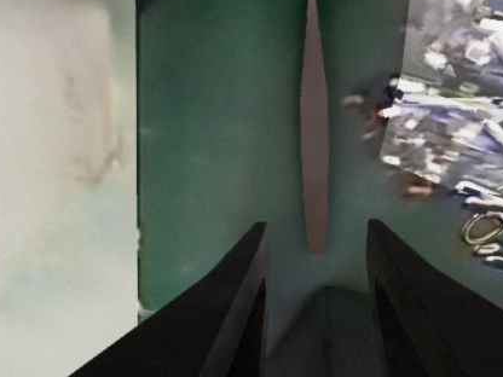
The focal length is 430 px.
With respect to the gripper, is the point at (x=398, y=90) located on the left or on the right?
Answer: Right
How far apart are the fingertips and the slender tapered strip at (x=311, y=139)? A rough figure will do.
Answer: Roughly 2 inches
